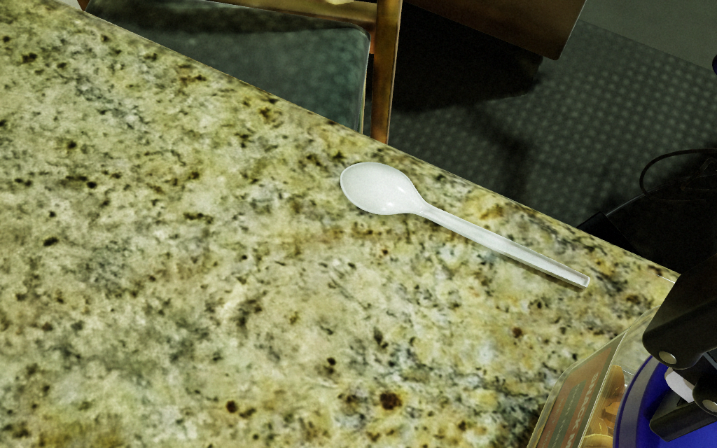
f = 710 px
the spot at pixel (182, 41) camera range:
0.907 meters.
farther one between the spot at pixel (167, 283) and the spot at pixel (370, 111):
The spot at pixel (370, 111).
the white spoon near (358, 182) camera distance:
0.460 meters.
